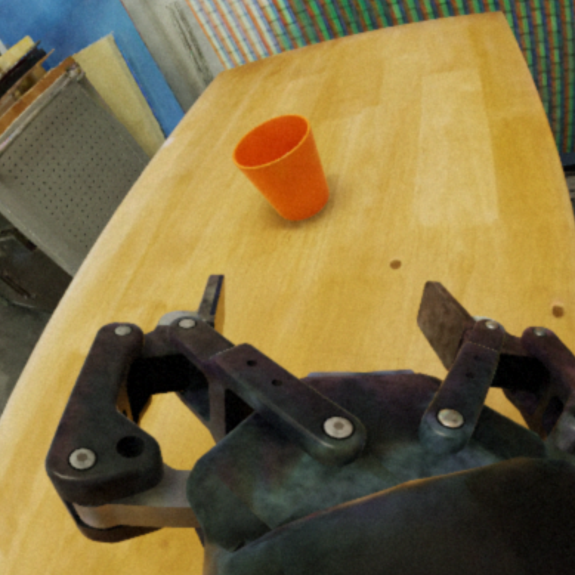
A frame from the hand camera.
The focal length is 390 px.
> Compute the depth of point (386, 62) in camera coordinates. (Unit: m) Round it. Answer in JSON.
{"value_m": 0.49}
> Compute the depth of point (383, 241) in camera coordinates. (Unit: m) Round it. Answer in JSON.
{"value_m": 0.32}
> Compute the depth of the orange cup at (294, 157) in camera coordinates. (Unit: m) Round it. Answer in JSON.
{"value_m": 0.31}
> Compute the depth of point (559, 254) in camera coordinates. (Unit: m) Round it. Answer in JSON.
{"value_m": 0.24}
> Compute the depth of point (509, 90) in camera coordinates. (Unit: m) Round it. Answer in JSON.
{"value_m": 0.35}
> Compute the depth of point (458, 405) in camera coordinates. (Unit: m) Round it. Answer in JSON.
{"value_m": 0.08}
